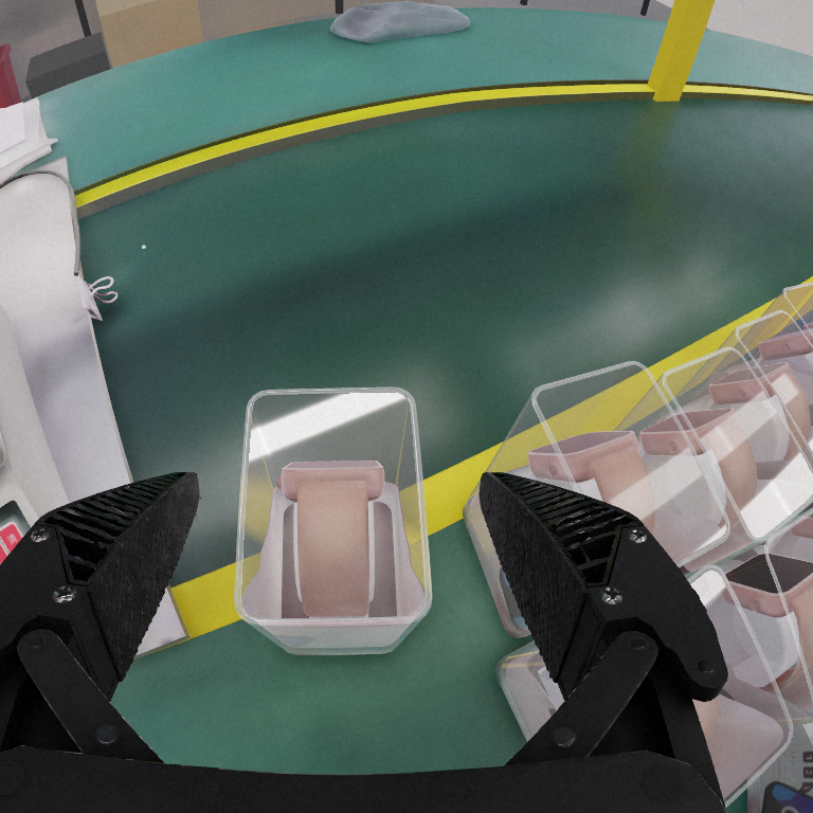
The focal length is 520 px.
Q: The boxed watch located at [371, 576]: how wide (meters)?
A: I'd estimate 0.063 meters.
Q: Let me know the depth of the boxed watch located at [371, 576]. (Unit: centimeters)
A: About 16.0 centimeters from the camera.
